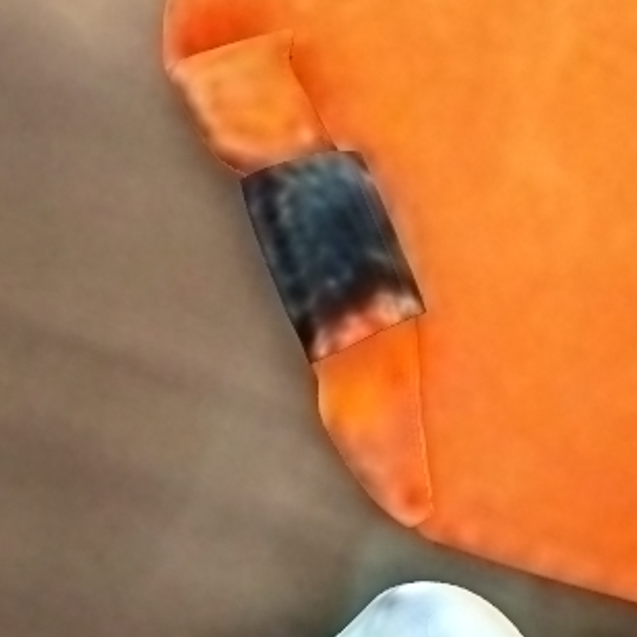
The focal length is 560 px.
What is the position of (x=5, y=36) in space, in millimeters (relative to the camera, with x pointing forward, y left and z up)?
(122, 57, 56)

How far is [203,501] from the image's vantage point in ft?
0.382

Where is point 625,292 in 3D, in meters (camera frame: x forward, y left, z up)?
(0.088, -0.055, 0.004)

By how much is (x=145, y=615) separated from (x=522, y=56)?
12.1 centimetres

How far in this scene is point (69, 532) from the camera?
0.407ft

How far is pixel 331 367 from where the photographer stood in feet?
0.308

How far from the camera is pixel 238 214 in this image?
0.111 metres

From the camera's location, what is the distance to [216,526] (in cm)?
11.6

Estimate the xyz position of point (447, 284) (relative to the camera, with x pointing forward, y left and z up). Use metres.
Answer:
(0.097, -0.024, 0.007)

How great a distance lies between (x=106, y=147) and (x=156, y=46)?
0.85 inches

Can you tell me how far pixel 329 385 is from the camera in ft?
0.311

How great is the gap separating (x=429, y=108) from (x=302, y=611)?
0.304 ft

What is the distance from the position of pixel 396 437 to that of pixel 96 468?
0.188 feet

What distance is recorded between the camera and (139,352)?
0.118 meters

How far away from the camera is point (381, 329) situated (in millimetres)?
92

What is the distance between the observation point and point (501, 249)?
94mm
